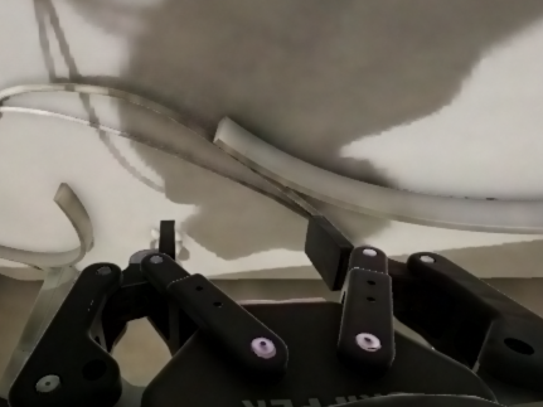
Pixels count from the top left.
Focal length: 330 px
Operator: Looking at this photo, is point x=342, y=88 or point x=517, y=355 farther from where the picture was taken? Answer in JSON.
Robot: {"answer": "point x=342, y=88"}
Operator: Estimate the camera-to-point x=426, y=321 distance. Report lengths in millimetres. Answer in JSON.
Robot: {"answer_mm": 137}
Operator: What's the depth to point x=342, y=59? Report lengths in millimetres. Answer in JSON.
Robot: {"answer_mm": 168}
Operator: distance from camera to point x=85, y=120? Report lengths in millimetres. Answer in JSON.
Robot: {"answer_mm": 204}
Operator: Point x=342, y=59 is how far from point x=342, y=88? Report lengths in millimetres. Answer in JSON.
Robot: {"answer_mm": 15}
